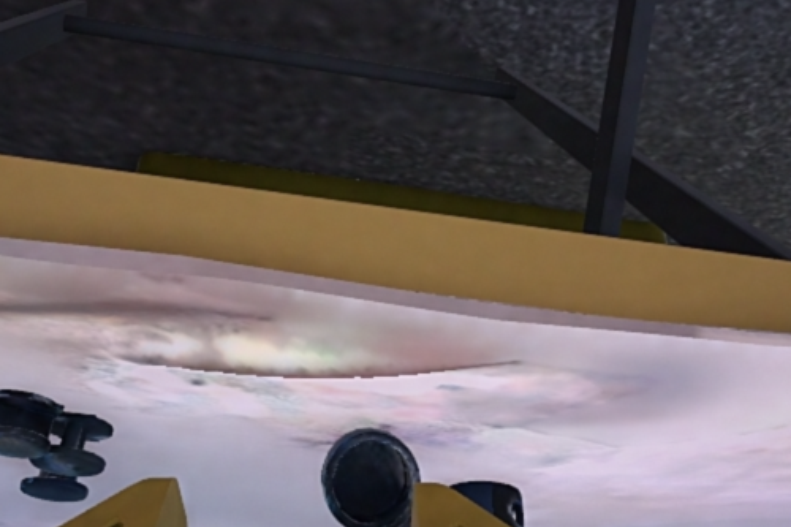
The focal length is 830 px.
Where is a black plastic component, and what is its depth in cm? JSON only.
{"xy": [75, 461], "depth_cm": 14.5}
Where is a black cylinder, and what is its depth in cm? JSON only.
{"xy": [375, 492], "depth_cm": 14.6}
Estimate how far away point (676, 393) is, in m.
0.128
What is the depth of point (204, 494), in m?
0.190
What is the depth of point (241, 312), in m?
0.112
